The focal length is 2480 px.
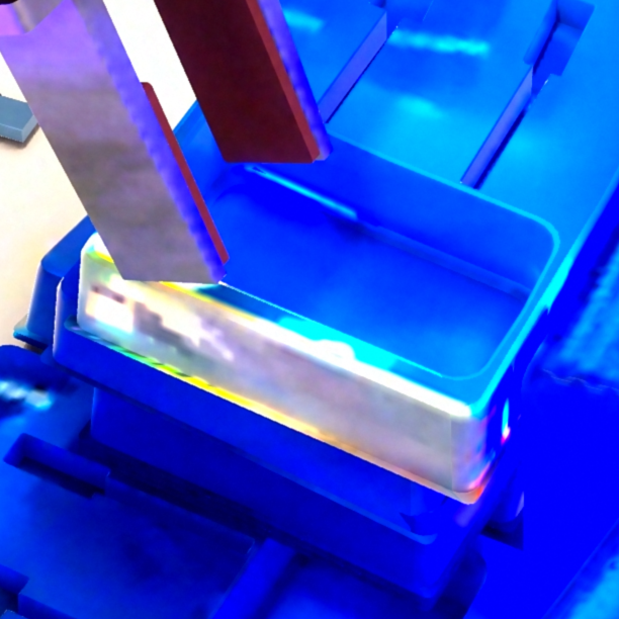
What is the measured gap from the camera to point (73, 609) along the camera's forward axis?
1.772 feet

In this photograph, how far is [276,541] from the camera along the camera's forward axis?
0.549 meters

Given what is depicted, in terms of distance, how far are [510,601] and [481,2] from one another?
0.139 meters

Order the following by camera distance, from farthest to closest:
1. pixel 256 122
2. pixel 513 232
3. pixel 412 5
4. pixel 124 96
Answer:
pixel 412 5 → pixel 513 232 → pixel 256 122 → pixel 124 96

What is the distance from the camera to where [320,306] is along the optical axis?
54.1cm

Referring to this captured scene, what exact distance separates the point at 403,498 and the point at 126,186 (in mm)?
97

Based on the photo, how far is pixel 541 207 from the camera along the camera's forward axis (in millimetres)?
533

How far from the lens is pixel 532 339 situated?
1.674 ft

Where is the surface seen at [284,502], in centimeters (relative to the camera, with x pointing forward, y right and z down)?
(54.1, -0.5, 4.2)

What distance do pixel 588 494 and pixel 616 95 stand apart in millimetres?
103

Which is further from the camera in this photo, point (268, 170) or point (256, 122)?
point (268, 170)

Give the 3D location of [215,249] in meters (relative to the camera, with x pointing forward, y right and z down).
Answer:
(0.474, -0.018, -0.012)

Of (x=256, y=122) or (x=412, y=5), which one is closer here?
(x=256, y=122)

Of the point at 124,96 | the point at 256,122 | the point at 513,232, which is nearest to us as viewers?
the point at 124,96

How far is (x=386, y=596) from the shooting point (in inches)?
22.43

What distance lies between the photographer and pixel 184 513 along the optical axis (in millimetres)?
560

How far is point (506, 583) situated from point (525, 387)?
0.076m

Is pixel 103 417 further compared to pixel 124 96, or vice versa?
pixel 103 417

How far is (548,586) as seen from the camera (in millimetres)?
521

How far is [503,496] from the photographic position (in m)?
0.559

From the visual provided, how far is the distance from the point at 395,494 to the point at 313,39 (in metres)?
0.114

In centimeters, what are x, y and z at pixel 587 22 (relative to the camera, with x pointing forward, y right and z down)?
(57.7, 6.5, -6.7)
